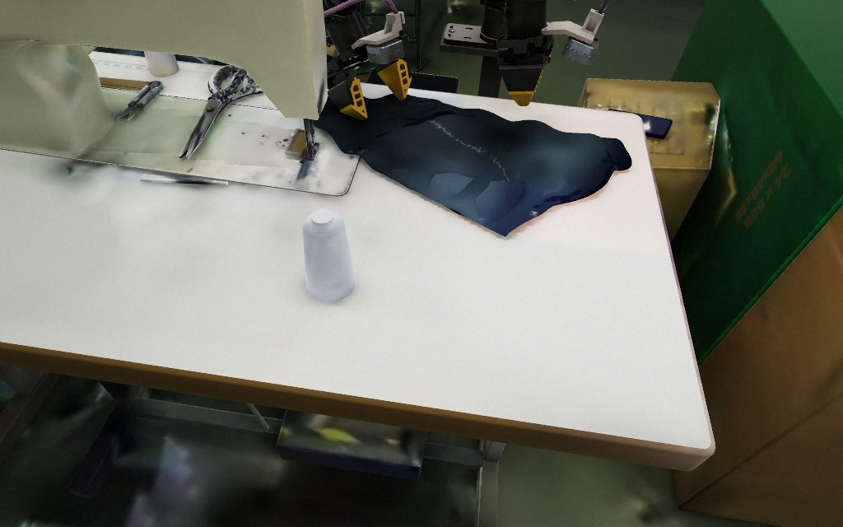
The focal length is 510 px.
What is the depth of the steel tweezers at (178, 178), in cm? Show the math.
True size ≈ 11.6 cm
Endpoints: (141, 177), (227, 181)
Size in the image = √((227 − 141)² + (181 − 177)²) = 86 px
Distance = focal length × true size / size in the image = 510 × 11.6 / 86 = 68.8 cm
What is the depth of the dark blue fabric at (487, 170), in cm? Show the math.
True size ≈ 39.3 cm
Endpoints: (330, 135), (591, 194)
Size in the image = √((591 − 330)² + (194 − 135)²) = 268 px
Distance = focal length × true size / size in the image = 510 × 39.3 / 268 = 74.8 cm
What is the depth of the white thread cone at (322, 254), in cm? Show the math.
True size ≈ 4.9 cm
Endpoints: (304, 256), (350, 253)
Size in the image = √((350 − 304)² + (256 − 253)²) = 46 px
Distance = focal length × true size / size in the image = 510 × 4.9 / 46 = 54.3 cm
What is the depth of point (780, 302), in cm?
94.0
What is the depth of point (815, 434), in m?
0.864
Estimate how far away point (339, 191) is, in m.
0.714
